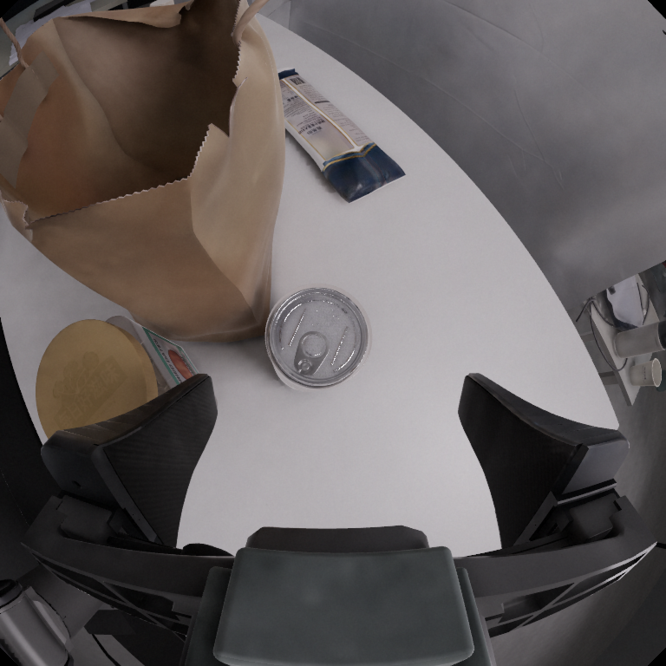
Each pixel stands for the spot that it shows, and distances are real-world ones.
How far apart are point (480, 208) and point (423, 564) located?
48.5 cm

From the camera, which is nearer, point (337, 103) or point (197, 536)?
point (197, 536)

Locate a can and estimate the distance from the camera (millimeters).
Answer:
(326, 347), 208 millimeters

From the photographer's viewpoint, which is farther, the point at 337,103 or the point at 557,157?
the point at 557,157

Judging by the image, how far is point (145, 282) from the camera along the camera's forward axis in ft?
0.394

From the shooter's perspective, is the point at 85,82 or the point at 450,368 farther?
the point at 450,368

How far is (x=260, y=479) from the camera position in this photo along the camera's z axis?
29.3cm

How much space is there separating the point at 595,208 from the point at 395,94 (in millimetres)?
650

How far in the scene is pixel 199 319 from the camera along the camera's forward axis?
0.198 metres

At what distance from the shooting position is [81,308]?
0.295 meters

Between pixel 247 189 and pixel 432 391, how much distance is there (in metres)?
0.292

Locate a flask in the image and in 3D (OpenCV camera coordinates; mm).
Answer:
[636, 341], at (738, 20, 517)

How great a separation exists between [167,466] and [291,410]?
0.230m

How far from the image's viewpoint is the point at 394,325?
0.348 metres

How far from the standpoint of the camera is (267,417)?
12.10 inches

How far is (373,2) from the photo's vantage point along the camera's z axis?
536mm

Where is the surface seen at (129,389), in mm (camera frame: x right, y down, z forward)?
(-114, 32, 150)

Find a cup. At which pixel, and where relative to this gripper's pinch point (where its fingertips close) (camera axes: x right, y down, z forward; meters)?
[641,377], offset (0.799, 0.091, 0.410)

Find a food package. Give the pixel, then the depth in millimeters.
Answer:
(314, 113), 367 millimeters

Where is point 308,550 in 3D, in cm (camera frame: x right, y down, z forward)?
(-0.2, 2.2, 2.7)

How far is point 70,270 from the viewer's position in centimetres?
9.3

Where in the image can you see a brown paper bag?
(197,123)
